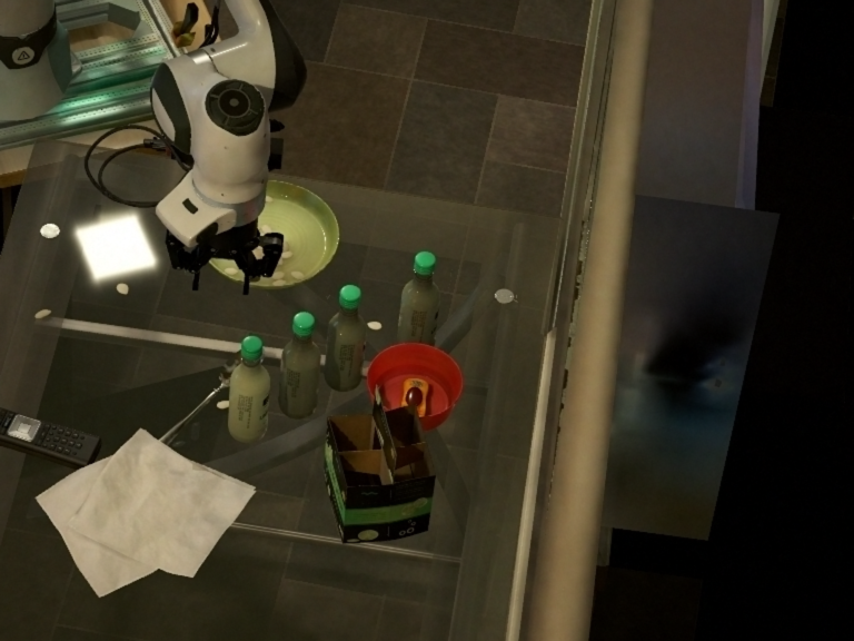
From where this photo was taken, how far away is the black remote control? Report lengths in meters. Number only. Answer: 3.89
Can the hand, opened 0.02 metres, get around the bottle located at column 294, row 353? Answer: No
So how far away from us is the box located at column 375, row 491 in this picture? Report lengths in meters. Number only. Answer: 3.78
